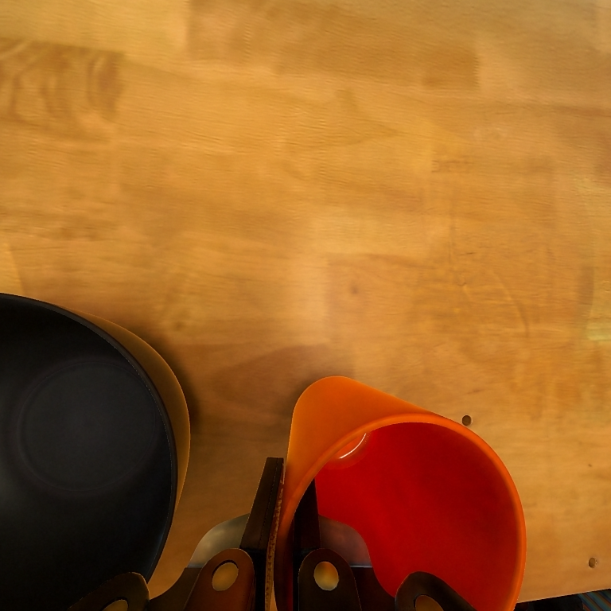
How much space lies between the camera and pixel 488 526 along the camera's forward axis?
7.3cm

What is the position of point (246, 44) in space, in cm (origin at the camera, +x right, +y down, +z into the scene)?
(-5.1, -22.3, 18.1)

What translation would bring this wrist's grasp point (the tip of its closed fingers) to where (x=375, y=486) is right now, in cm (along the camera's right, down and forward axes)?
(4.4, 2.6, 2.9)

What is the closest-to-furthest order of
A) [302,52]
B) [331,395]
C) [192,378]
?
[331,395] → [192,378] → [302,52]

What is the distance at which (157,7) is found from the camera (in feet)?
0.572

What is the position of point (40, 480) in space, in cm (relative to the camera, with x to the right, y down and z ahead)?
(-17.6, 11.6, 14.0)

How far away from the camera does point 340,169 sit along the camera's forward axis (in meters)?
0.184

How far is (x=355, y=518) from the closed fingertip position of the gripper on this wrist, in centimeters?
4.6

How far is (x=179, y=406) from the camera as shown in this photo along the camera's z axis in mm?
113

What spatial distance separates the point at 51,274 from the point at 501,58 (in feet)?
1.462

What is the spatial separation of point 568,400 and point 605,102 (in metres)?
0.312

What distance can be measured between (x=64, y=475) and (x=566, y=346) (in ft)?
1.383

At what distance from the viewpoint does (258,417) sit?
165 mm

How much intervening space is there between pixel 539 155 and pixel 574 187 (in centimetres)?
4.9

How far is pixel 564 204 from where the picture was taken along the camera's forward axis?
0.687 ft

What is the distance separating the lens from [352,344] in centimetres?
17.6

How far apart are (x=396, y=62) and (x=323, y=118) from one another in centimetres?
9.4

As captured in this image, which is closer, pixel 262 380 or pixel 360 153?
pixel 262 380

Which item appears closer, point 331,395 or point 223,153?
point 331,395

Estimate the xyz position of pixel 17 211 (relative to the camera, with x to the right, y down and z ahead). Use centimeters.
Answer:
(-21.0, -6.9, 15.4)

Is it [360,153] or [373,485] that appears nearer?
[373,485]

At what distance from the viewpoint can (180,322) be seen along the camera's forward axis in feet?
0.532

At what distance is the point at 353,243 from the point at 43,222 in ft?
0.773

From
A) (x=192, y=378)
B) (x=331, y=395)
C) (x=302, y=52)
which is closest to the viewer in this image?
(x=331, y=395)

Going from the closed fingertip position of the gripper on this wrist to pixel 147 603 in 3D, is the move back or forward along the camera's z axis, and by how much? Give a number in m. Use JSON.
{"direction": "back", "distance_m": 0.046}

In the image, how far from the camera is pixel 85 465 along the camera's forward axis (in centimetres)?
14.5

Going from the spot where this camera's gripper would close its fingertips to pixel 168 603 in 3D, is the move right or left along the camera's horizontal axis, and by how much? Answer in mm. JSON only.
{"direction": "left", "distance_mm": 22}
